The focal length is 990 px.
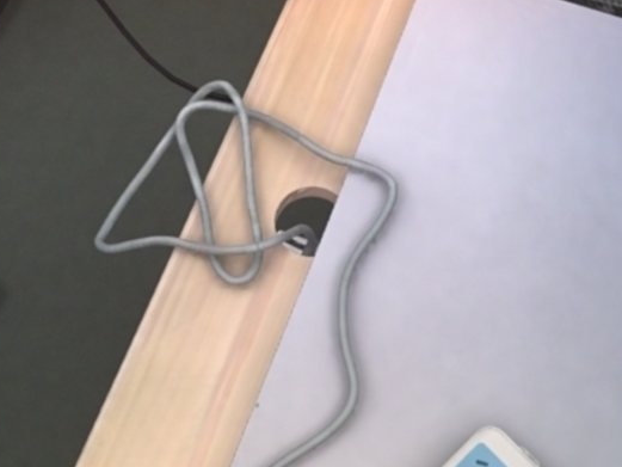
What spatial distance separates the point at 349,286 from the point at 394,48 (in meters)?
0.227

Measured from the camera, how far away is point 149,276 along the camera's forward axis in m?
1.432

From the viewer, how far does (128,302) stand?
1416 millimetres

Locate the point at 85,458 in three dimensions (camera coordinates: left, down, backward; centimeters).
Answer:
(15.8, 15.7, -69.5)

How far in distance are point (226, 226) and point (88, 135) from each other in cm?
81.4

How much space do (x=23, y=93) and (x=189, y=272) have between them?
903mm

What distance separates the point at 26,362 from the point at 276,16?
0.668 metres

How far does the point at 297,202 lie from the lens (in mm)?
1480

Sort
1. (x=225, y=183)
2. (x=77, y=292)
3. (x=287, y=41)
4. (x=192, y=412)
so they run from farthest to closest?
(x=77, y=292) → (x=287, y=41) → (x=225, y=183) → (x=192, y=412)

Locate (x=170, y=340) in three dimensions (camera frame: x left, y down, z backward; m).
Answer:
(0.103, 0.079, -0.729)

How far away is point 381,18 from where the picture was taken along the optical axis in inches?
33.00

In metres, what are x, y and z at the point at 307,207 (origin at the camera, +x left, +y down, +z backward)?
(0.005, -0.039, -1.478)

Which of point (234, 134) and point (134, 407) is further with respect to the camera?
point (234, 134)

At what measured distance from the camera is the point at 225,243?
0.759m

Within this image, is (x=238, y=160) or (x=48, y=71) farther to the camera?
(x=48, y=71)

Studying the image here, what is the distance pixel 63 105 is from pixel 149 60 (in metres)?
0.151

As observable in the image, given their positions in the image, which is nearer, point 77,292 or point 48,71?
point 77,292

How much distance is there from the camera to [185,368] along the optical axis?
72.1cm

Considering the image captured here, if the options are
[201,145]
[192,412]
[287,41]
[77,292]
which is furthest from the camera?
[201,145]

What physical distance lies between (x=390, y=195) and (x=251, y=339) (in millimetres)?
148

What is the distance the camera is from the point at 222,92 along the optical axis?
5.082ft

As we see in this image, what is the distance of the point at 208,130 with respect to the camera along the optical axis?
1.523m

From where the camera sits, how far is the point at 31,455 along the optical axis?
1332 mm
